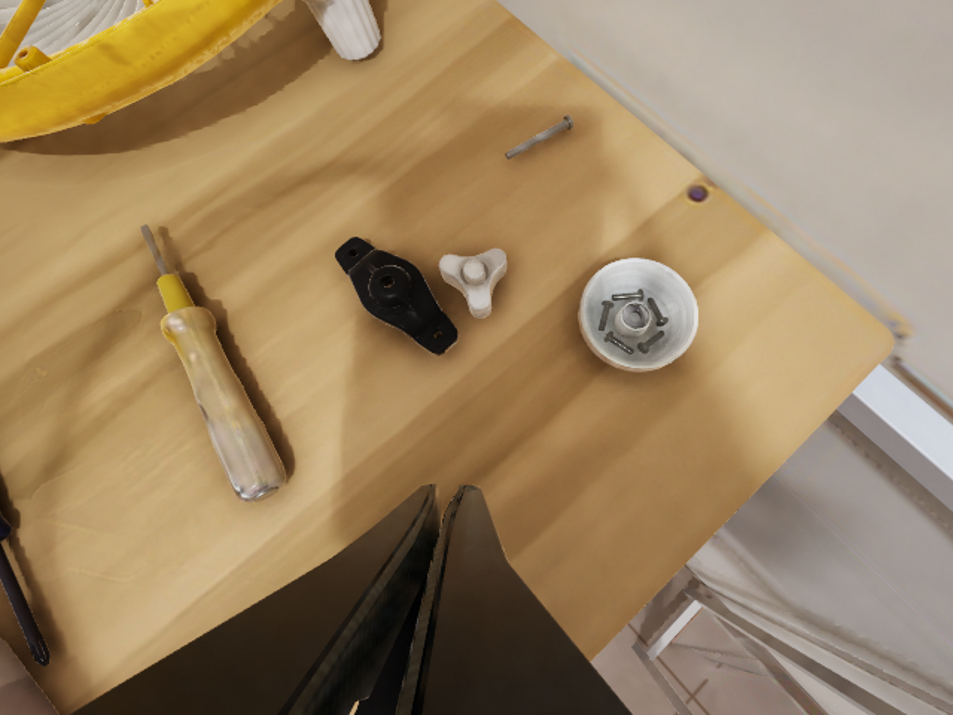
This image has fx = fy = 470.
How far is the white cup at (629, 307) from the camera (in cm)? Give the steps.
True size ≈ 3.9 cm
Edge pixels: (595, 273), (678, 356)
Apparent size = √((678 − 595)² + (356 − 273)²) = 117 px
Depth = focal length × true size / apparent size = 470 × 3.9 / 117 = 15.7 cm
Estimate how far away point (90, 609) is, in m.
0.149
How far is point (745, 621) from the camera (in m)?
0.729
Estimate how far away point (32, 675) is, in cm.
14.5
